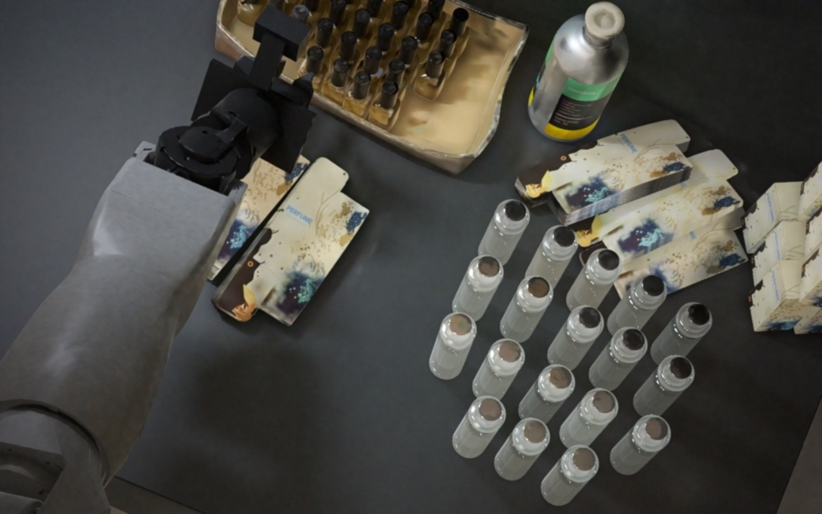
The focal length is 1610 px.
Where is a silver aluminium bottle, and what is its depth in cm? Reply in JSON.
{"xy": [589, 78], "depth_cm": 145.4}
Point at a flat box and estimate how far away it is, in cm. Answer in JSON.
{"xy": [585, 191], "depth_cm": 152.0}
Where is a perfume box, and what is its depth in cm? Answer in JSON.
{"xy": [770, 250], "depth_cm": 149.9}
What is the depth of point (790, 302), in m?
1.45
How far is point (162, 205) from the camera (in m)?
1.20
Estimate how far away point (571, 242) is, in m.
1.42
